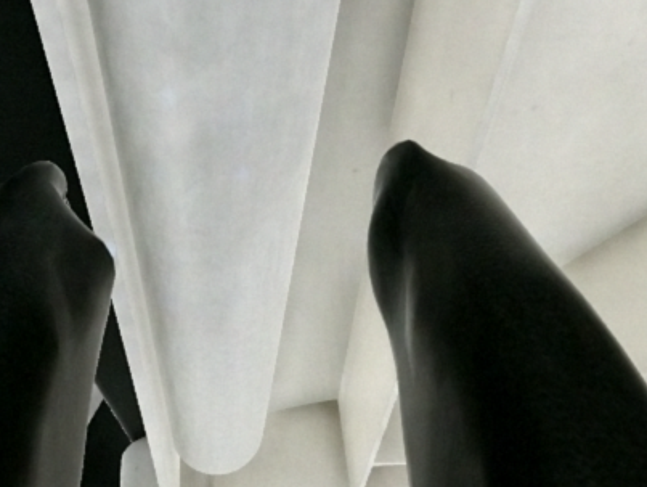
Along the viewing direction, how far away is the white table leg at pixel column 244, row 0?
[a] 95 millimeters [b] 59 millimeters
a
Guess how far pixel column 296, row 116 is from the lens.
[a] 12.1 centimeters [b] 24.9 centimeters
a
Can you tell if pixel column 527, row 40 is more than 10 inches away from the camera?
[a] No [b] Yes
a
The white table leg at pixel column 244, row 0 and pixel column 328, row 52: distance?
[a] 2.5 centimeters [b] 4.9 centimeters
a
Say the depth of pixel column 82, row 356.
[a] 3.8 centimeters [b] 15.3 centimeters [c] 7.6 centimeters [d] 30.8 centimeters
c
